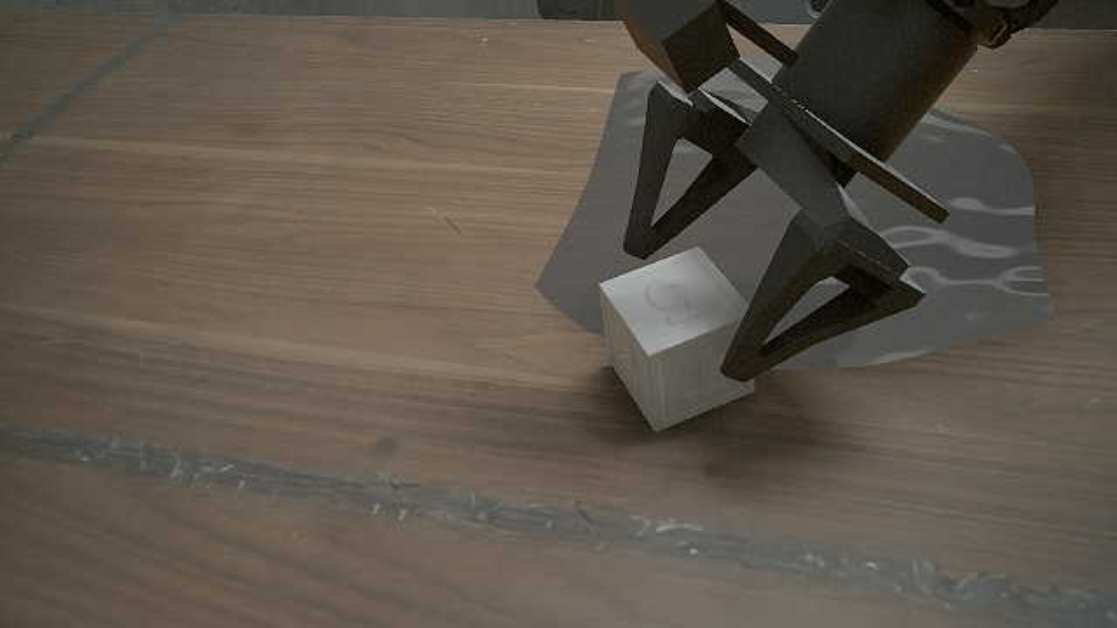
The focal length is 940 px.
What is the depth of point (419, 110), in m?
0.671
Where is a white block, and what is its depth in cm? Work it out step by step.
Position in the image: (644, 307)
Edge pixels: (652, 263), (708, 409)
Apparent size = √((708 − 652)² + (409 − 263)²) = 156 px
True size ≈ 7.0 cm
Depth = focal length × true size ÷ apparent size = 940 × 7.0 ÷ 156 = 42.2 cm
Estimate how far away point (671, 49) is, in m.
0.311
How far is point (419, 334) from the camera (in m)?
0.490
